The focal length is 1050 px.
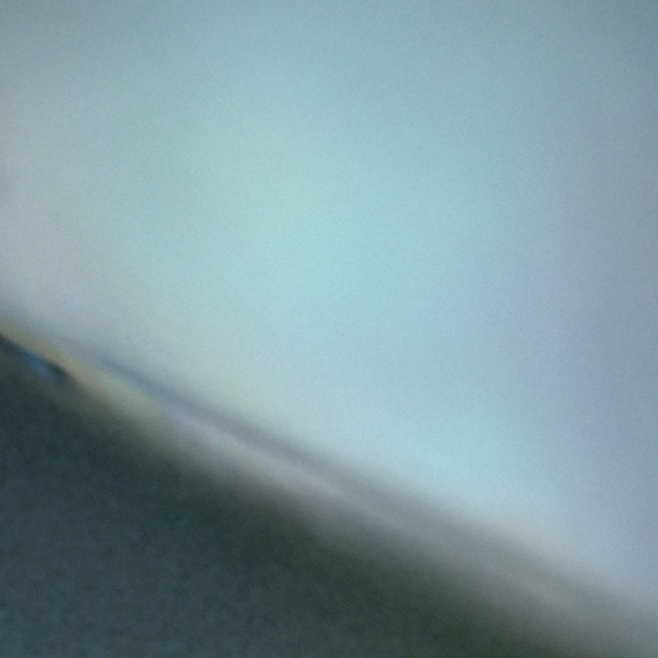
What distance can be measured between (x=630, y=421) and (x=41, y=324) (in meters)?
0.29

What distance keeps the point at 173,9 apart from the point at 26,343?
0.780 ft

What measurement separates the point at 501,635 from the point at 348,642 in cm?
10.4

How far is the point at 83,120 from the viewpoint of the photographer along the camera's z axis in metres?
0.40

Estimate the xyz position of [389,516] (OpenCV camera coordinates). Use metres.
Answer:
(0.025, 0.078, 0.440)

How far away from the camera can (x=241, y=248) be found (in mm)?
390

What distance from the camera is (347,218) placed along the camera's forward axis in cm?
35.1

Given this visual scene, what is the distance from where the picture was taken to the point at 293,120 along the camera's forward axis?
338mm

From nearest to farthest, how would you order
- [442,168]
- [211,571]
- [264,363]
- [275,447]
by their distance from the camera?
1. [442,168]
2. [264,363]
3. [275,447]
4. [211,571]

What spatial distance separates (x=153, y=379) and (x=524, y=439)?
0.19m

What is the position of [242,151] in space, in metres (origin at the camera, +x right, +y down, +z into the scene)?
(-0.030, -0.061, 0.359)

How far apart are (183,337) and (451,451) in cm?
12.6

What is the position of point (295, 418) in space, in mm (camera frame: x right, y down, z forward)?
(-14, 37, 436)

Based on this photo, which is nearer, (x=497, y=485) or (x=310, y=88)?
(x=310, y=88)

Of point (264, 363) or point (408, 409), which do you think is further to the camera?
point (264, 363)

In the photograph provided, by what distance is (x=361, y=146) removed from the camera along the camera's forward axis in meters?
0.33

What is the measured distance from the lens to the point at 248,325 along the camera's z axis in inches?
16.35

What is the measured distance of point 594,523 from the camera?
1.225ft

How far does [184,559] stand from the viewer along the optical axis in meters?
0.57

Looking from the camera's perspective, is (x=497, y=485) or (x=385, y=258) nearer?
(x=385, y=258)

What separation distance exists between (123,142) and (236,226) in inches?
2.10

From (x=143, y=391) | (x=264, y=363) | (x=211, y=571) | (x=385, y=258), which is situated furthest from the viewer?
(x=211, y=571)

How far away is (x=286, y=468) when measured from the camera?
1.513ft
